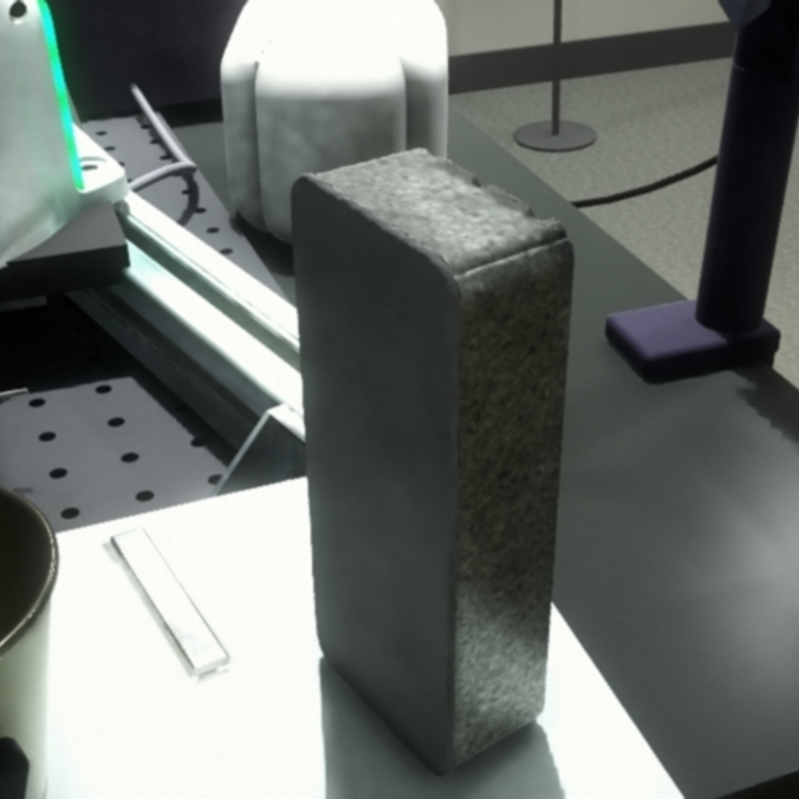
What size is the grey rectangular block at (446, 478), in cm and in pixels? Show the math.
Actual span: about 12.9 cm
Endpoints: (427, 151), (463, 761)
Span in the image = sqrt((463 - 427)^2 + (761 - 151)^2) = 611 px
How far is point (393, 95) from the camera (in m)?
0.597
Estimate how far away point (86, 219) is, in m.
0.532
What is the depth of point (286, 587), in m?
0.345
